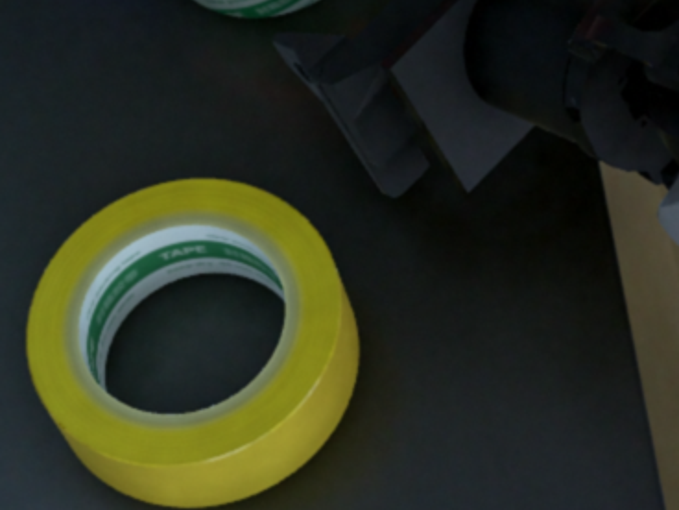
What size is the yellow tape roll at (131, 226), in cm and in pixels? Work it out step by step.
Real size ≈ 12.3 cm
Edges: (121, 197), (267, 489)
Size in pixels = sqrt((267 - 121)^2 + (489 - 197)^2) = 326 px
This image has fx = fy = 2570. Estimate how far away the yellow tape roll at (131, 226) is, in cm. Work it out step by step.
Distance = focal length * real size / size in pixels = 2570 * 12.3 / 326 = 97.0 cm
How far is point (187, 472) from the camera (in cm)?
90.6
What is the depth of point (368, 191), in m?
0.978
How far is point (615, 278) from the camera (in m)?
0.934
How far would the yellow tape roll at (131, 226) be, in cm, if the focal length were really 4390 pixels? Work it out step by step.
Distance = focal length * real size / size in pixels = 4390 * 12.3 / 326 = 165.6 cm
